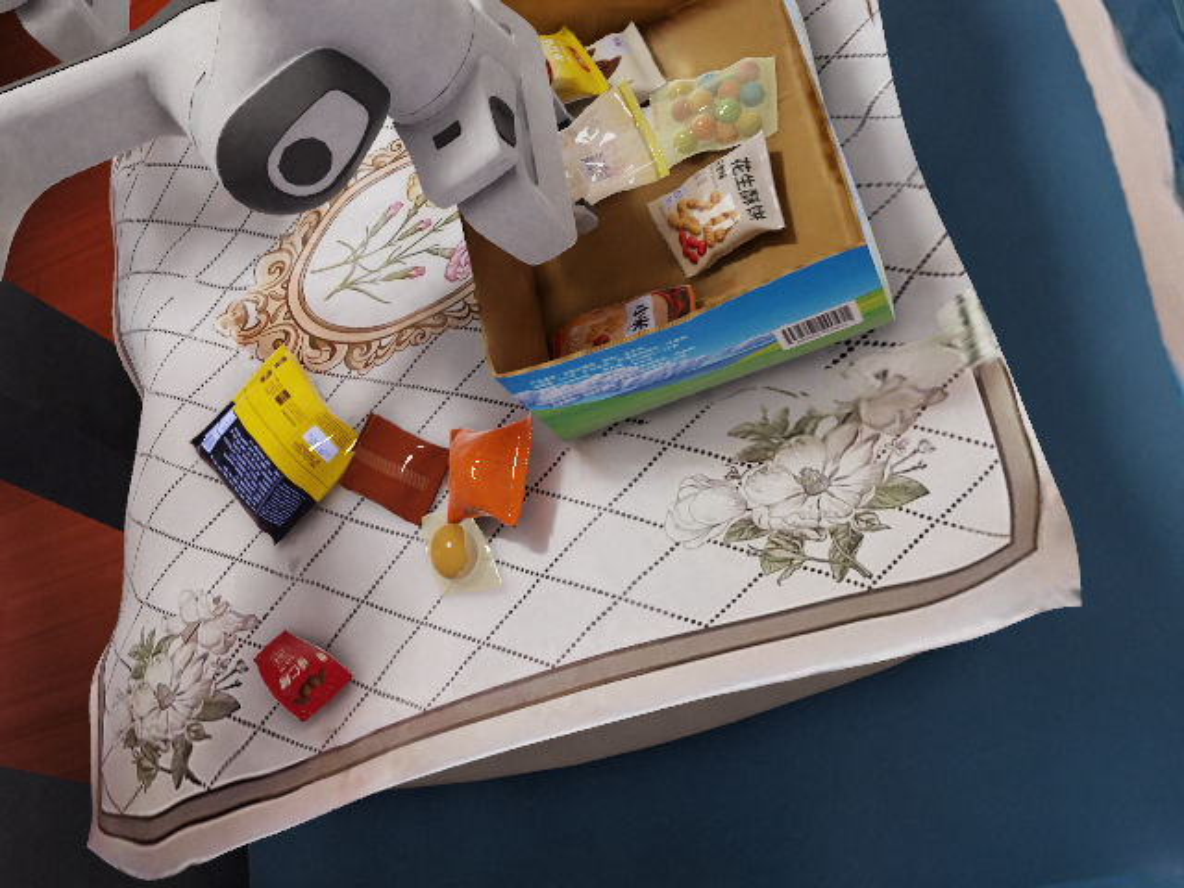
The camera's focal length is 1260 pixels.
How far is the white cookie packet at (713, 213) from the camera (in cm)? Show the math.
True span ~ 9.0 cm
Edges: (666, 241), (773, 178)
Span in the image = sqrt((773 - 666)**2 + (241 - 178)**2) = 124 px
Depth = focal length * true span / span in the image = 1260 * 9.0 / 124 = 91.5 cm
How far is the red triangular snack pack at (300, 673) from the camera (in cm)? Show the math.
True span ~ 6.1 cm
Edges: (270, 643), (327, 701)
Span in the image = sqrt((327 - 270)**2 + (701 - 643)**2) = 81 px
Depth = focal length * true span / span in the image = 1260 * 6.1 / 81 = 94.9 cm
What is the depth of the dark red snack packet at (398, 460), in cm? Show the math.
True span ~ 5.9 cm
Edges: (378, 504), (412, 433)
Span in the image = sqrt((412 - 378)**2 + (504 - 433)**2) = 79 px
Depth = focal length * true span / span in the image = 1260 * 5.9 / 79 = 94.1 cm
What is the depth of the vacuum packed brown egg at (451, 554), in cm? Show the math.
True span ~ 4.4 cm
Edges: (429, 562), (488, 542)
Span in the image = sqrt((488 - 429)**2 + (562 - 542)**2) = 62 px
Depth = focal length * true span / span in the image = 1260 * 4.4 / 62 = 89.4 cm
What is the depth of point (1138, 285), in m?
1.132
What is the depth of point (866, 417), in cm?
84.8
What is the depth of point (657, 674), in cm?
80.9
